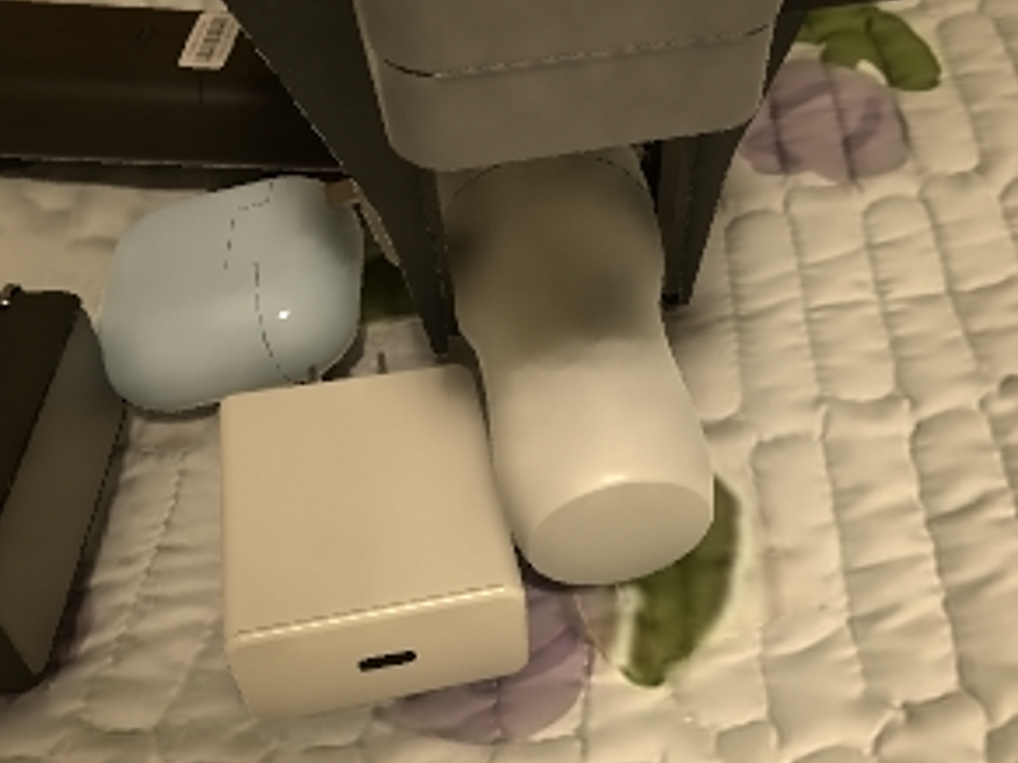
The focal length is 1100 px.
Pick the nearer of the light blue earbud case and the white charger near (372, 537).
the white charger
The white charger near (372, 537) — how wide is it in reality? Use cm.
roughly 4 cm
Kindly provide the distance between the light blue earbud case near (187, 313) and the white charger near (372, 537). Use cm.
roughly 7 cm
